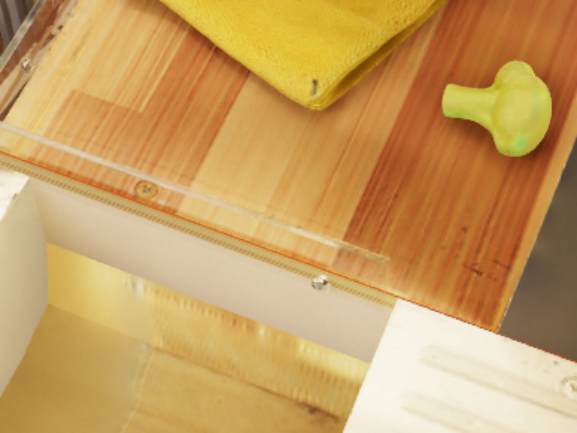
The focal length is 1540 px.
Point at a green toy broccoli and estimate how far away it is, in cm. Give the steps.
Pixel: (515, 126)
Edge pixels: (484, 127), (527, 64)
Size in pixels = √((527 − 484)² + (127 − 64)²) = 76 px
Actual size ≈ 2.8 cm
Depth = focal length × actual size ÷ size in pixels = 1540 × 2.8 ÷ 76 = 56.7 cm
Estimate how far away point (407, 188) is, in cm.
55.6
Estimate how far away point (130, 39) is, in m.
0.594
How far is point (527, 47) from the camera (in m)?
0.593
